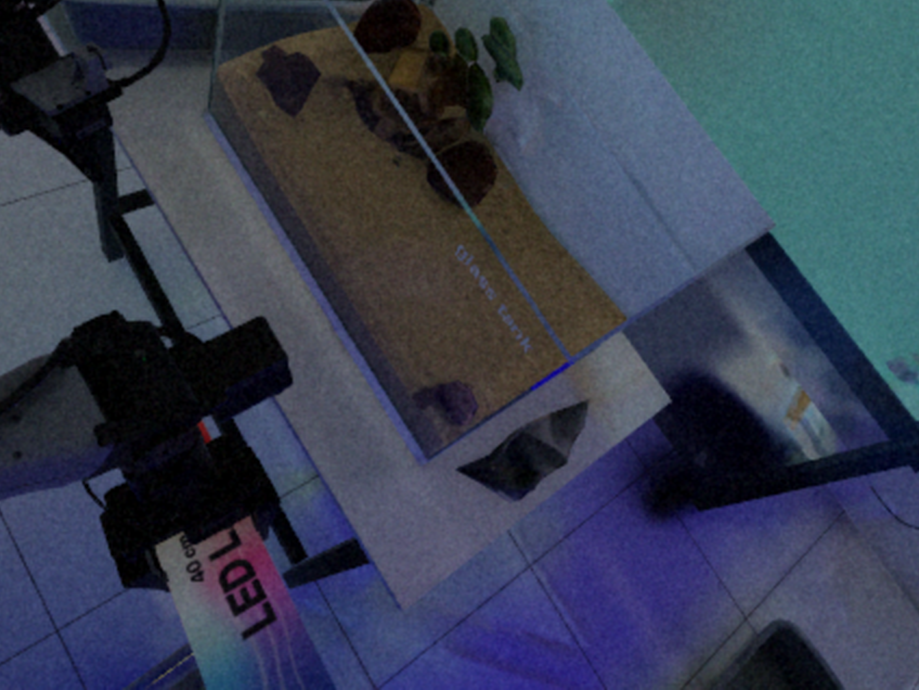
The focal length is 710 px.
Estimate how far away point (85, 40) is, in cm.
86.6
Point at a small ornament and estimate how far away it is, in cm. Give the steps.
Pixel: (443, 85)
Opposite edges: (425, 47), (463, 138)
Size in pixels = sqrt((463 - 425)^2 + (138 - 47)^2) = 99 px
Real size ≈ 12.2 cm
Distance = focal length * real size / size in pixels = 710 * 12.2 / 99 = 87.5 cm
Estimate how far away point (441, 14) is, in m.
0.936
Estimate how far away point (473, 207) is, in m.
0.904
